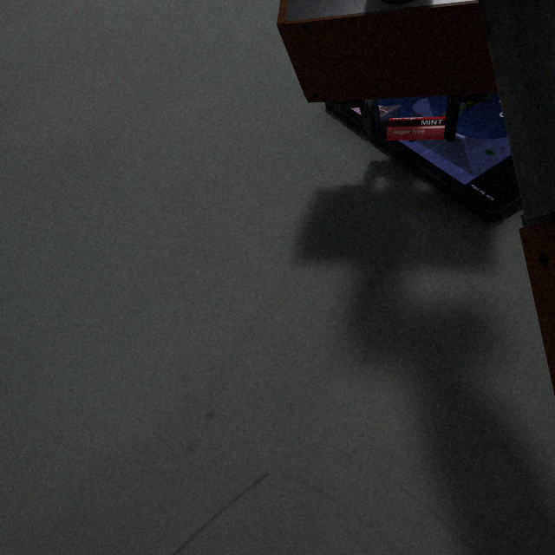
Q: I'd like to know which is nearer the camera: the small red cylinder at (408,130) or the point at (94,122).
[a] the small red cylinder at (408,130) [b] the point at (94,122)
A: a
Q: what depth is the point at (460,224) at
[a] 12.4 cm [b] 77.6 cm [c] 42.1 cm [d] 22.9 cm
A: c
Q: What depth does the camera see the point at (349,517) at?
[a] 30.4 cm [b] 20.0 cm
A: a
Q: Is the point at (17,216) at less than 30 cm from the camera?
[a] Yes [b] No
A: b
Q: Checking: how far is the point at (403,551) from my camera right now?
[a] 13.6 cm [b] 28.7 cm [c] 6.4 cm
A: b
